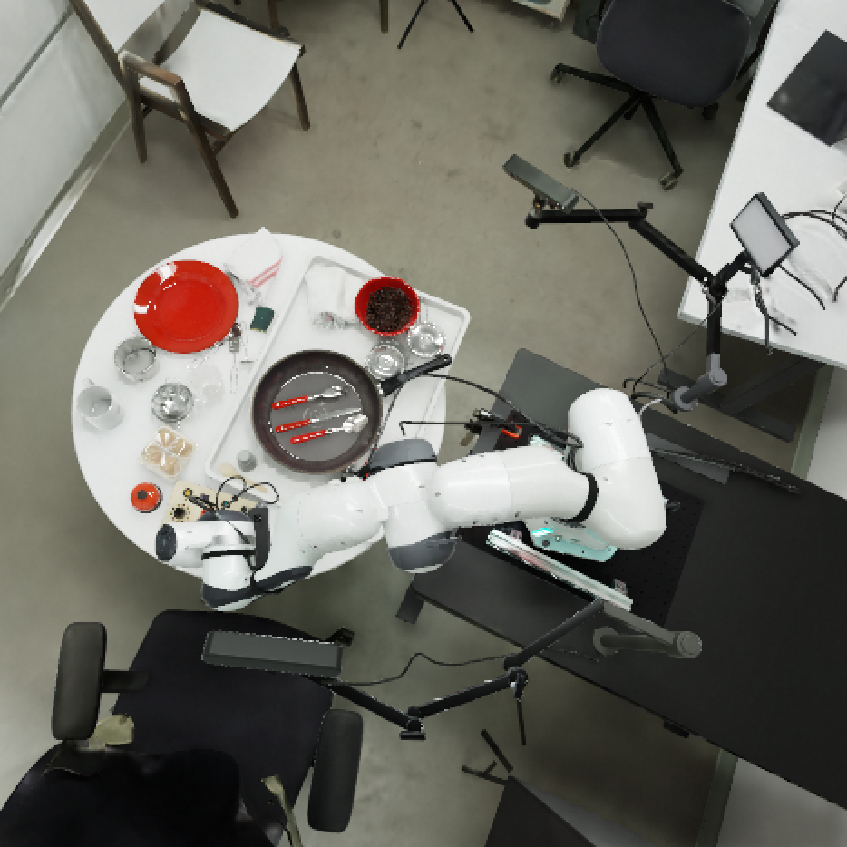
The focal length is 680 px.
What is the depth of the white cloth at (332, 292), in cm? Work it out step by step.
Physical size ≈ 15.6 cm
Opposite edges: (329, 326), (335, 266)
Size in the image = √((335 - 329)² + (326 - 266)²) = 60 px
Distance from the camera = focal length × physical size / size in the image = 680 × 15.6 / 60 = 176.8 cm
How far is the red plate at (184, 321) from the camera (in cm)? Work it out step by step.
Physical size ≈ 25.7 cm
Opposite edges: (134, 306), (238, 306)
Size in the image = 238 - 134 = 104 px
Distance from the camera = focal length × physical size / size in the image = 680 × 25.7 / 104 = 168.0 cm
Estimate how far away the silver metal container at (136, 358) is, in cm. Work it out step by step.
Physical size ≈ 11.2 cm
Opposite edges: (121, 342), (155, 377)
Size in the image = √((155 - 121)² + (377 - 342)²) = 49 px
Distance from the camera = focal length × physical size / size in the image = 680 × 11.2 / 49 = 155.4 cm
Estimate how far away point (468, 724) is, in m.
2.169
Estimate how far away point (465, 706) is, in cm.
218.4
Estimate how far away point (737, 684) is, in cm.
135.7
